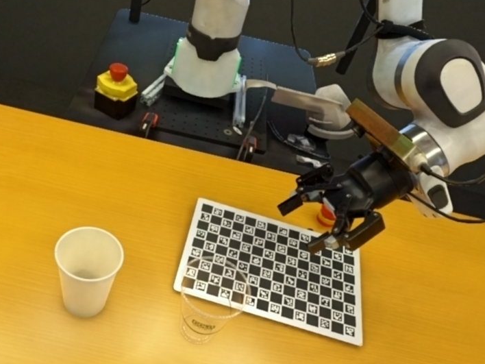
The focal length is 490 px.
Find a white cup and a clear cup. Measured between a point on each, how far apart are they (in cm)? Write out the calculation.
White cup: at (76, 258), depth ~ 69.1 cm
Clear cup: at (207, 311), depth ~ 72.3 cm
Difference in the image plane ~ 20.5 cm
Depth difference = 72.3 - 69.1 = 3.2 cm
Total distance = sqrt(difference in the image plane**2 + depth difference**2) = sqrt(20.5**2 + 3.2**2) = 20.7 cm
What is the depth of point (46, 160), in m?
0.899
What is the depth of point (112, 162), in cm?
93.1
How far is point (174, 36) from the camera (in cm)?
139.7
